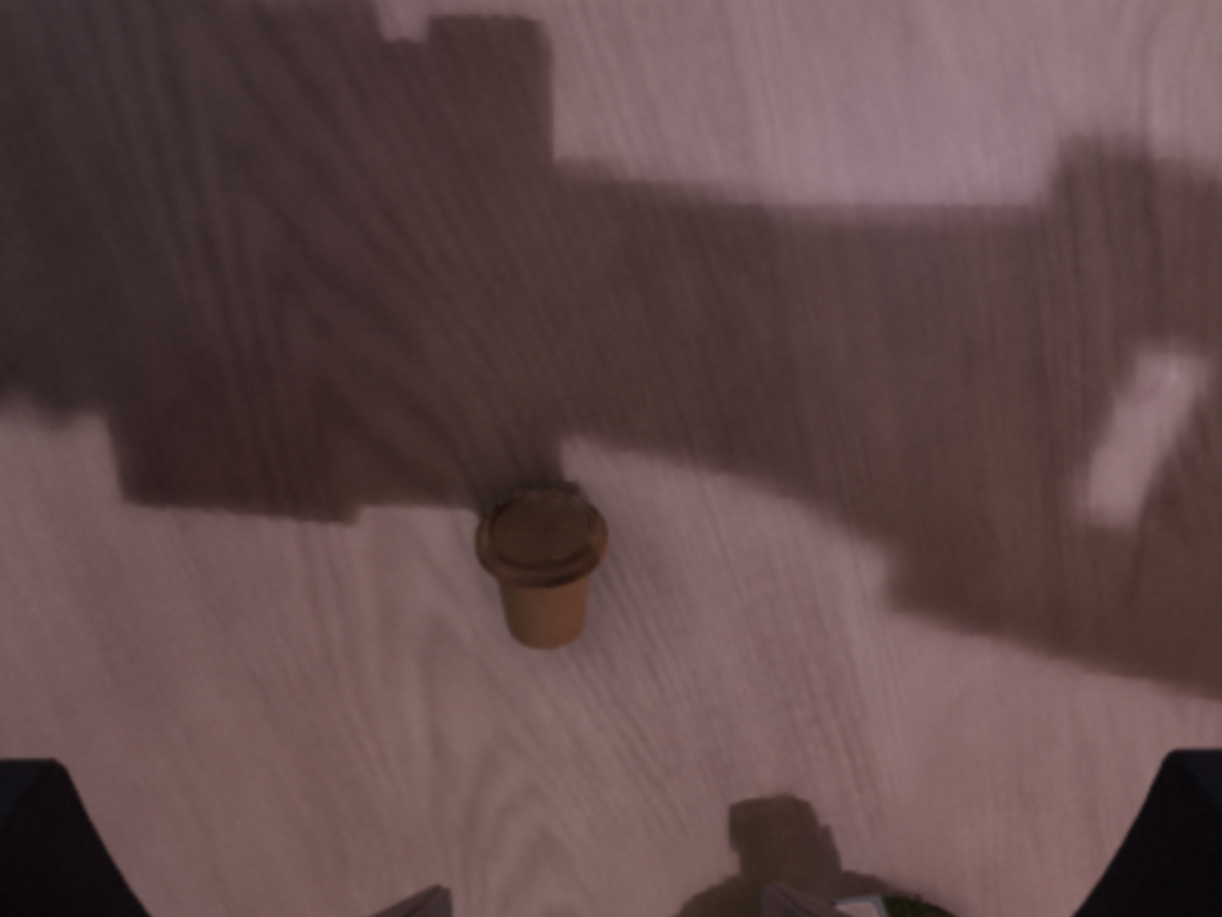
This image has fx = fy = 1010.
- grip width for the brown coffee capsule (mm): 24
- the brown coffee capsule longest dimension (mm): 37
